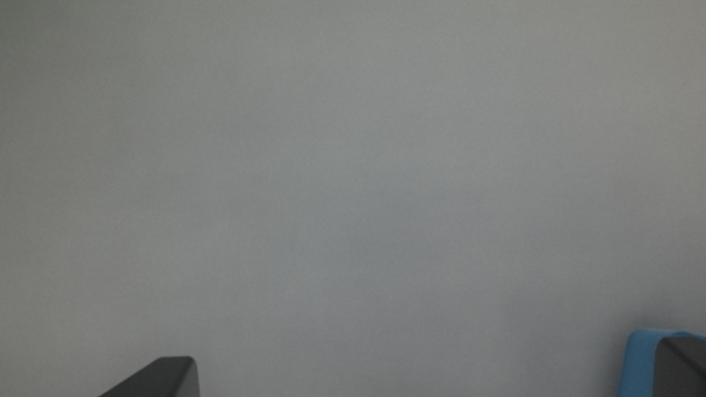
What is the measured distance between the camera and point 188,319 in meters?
0.173

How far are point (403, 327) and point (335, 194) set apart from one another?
1.06 inches

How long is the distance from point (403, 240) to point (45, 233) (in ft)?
0.209

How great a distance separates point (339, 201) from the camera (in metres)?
0.175

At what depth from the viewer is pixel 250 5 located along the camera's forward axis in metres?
0.179

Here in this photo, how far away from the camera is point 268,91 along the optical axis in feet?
0.583

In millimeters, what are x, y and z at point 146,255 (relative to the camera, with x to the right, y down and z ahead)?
(-37, 10, 174)

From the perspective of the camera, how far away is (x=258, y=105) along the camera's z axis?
0.177 metres

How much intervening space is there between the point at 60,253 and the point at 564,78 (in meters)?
0.096

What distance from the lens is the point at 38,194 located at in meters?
0.176

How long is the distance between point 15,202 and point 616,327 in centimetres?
11.0

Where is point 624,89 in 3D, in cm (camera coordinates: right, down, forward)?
(5.0, -2.0, 17.7)

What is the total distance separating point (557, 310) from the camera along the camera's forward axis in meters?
0.173

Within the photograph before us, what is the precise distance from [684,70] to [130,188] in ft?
0.340

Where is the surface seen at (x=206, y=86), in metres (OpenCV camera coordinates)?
(-0.027, -0.020, 0.178)

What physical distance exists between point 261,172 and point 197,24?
3.0 cm

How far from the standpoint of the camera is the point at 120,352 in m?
0.172

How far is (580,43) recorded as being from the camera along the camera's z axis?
178mm
